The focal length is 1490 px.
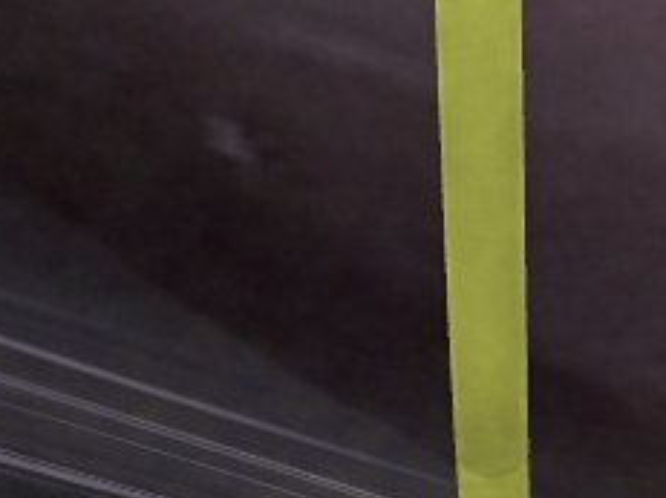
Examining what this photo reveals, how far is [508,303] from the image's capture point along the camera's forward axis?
0.064m

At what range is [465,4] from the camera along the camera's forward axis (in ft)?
0.195

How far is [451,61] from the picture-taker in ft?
0.198

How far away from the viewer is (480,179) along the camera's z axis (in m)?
0.062

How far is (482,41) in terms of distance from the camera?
6.0 centimetres

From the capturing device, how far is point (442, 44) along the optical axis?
6.1 centimetres

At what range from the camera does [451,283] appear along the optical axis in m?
0.065

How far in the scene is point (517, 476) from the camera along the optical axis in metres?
0.069

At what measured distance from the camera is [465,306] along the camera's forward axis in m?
0.065
